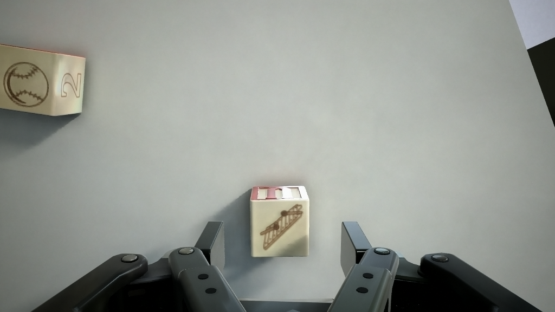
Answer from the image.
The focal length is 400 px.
> If I'm looking through this camera, how far away is the letter block near x=288, y=234, in millimetres?
205
> gripper aperture needed for the letter block near x=288, y=234, in millimetres?
30
